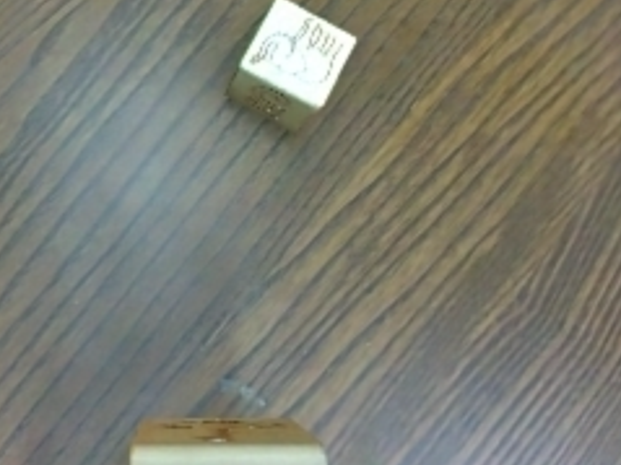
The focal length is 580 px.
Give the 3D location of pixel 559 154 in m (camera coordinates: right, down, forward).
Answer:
(0.093, -0.032, 0.253)

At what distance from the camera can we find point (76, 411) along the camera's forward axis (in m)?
0.181

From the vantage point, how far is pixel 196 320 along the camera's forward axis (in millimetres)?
197

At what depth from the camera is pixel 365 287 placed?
21.9cm

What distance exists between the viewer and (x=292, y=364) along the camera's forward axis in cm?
20.7

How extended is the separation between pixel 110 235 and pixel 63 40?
7.4 cm

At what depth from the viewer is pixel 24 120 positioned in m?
0.185

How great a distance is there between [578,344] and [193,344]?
140 millimetres

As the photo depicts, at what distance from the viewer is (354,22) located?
232 mm

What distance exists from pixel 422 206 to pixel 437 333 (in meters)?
0.046

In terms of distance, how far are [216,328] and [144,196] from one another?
0.170ft

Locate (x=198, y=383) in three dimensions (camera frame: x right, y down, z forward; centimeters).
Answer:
(-3.8, 4.9, 19.5)

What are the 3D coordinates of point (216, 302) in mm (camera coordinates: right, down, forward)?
(-33, 24, 200)

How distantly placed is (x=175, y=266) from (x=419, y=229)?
3.59 inches

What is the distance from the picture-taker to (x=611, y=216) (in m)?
0.256

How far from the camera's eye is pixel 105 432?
0.183 m

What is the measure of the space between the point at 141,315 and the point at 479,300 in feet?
0.400

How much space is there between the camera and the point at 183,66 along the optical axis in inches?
8.15
